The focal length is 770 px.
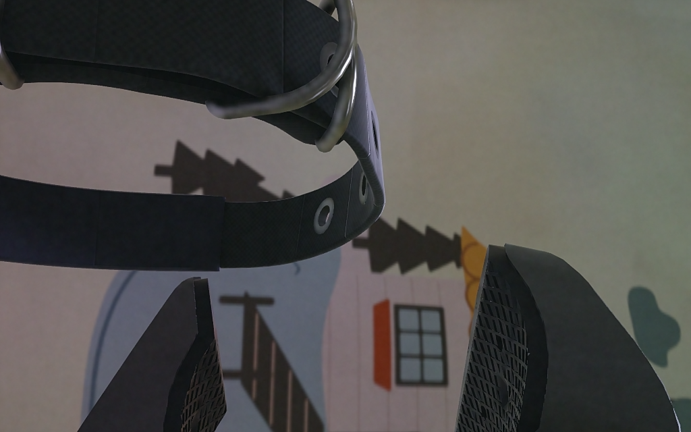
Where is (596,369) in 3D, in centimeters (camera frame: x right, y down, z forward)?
(3.1, 1.9, 9.5)

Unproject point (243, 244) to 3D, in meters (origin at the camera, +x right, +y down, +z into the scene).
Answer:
(-0.028, 0.008, 0.213)

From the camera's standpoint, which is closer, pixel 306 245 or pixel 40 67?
pixel 40 67

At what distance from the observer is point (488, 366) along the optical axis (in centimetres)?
11.8

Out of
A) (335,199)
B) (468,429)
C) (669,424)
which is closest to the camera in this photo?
(669,424)

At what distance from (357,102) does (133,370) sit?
0.055 metres

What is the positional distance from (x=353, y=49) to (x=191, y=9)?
0.074 feet

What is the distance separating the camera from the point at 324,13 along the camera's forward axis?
12.1 cm

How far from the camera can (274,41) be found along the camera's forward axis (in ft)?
0.363

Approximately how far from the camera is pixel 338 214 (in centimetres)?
18.9

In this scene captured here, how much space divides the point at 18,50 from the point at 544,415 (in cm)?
7.8

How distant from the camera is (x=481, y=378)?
0.121 metres

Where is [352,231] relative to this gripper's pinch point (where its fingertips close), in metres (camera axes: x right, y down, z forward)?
(0.002, -0.009, 0.036)

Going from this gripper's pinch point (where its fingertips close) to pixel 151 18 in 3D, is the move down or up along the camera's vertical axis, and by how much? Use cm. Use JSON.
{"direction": "up", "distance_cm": 3.8}

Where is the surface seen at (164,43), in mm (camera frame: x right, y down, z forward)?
(-23, -22, 100)

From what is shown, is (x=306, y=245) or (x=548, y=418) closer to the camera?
(x=548, y=418)

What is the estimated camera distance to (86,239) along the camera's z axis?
0.205 m

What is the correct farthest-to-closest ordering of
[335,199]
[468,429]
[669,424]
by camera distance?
[335,199]
[468,429]
[669,424]

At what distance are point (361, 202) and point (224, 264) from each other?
0.182 feet

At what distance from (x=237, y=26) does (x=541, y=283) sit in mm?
54

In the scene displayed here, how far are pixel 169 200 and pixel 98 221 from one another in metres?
0.020

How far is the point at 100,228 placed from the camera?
20.7 centimetres

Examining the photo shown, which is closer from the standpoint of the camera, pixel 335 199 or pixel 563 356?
pixel 563 356

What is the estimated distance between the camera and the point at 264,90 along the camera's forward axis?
4.21 inches

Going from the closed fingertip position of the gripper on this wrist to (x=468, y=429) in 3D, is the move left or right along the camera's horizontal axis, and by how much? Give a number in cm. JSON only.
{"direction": "right", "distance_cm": 2.1}

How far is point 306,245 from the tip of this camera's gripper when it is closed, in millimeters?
59

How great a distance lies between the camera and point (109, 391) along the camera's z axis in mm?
113
